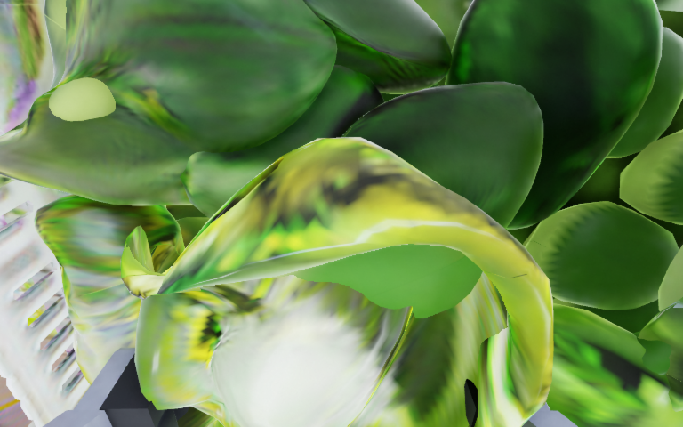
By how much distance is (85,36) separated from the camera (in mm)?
100

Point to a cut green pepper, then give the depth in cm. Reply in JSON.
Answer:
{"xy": [391, 269], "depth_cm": 6.1}

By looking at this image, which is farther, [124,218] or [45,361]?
[45,361]

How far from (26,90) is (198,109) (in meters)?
0.112

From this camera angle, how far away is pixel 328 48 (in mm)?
97

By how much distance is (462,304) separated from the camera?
71 mm

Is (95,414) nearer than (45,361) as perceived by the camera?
Yes

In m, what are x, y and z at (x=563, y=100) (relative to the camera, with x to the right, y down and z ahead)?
(0.075, -0.038, 0.121)

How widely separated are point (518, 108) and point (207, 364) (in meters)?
0.103

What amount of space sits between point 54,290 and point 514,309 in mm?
207

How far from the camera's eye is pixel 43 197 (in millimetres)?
163

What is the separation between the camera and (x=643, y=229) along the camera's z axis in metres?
0.165

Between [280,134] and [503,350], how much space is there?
0.079m

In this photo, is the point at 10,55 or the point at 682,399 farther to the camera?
the point at 10,55

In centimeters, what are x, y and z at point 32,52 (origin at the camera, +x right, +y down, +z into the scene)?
(-12.9, -6.8, 15.0)

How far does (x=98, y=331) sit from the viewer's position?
0.382 feet

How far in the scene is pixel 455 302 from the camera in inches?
2.78

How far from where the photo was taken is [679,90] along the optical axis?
14.7cm
